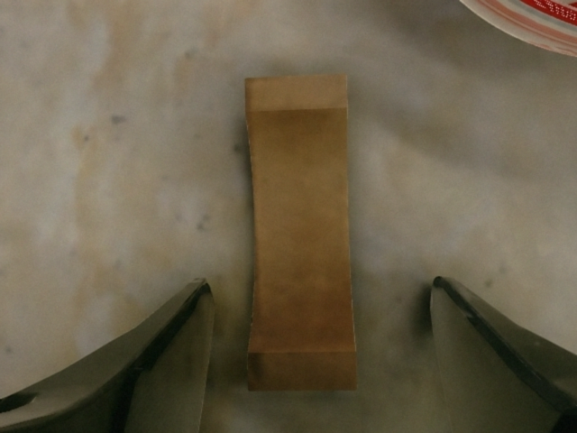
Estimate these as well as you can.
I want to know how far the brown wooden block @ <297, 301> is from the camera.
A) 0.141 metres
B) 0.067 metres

A

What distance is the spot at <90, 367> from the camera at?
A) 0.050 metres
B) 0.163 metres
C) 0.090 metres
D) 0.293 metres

C

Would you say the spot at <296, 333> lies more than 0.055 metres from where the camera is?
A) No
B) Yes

B

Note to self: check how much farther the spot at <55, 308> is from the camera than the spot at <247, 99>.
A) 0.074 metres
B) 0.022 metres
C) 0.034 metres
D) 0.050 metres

B

